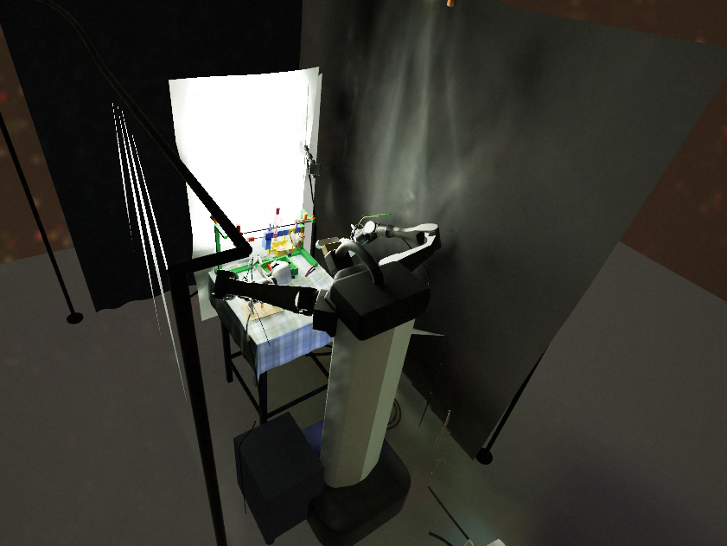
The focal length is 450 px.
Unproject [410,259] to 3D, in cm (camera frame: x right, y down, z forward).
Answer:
(17.2, -5.1, 167.3)

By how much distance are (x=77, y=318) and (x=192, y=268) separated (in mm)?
2751

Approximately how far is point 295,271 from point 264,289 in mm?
736

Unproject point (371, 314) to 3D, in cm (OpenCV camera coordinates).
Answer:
(2.2, 12.1, 130.3)

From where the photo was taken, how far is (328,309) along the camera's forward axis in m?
1.40

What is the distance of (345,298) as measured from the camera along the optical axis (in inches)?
52.96

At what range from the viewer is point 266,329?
185.7 cm

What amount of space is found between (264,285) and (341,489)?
3.471 feet

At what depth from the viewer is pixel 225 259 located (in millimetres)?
554

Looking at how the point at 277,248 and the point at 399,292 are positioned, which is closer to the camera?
the point at 399,292

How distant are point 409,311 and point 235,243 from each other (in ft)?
2.92

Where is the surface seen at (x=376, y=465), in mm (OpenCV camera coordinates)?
(58, 874, 2041)

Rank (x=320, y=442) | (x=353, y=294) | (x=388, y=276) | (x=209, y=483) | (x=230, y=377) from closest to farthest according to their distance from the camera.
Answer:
(x=209, y=483) → (x=353, y=294) → (x=388, y=276) → (x=320, y=442) → (x=230, y=377)

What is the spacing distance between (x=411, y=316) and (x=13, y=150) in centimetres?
205.9

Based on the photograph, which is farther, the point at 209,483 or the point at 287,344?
the point at 287,344

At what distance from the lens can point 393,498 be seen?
193.6 centimetres

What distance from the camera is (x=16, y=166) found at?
213.3 centimetres

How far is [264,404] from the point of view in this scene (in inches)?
82.68

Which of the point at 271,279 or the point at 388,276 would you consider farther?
the point at 271,279

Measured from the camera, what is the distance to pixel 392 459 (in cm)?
207.5

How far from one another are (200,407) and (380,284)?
2.622 feet

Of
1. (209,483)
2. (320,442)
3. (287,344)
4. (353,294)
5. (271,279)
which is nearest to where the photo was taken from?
(209,483)

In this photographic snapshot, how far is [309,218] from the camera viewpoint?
6.828ft
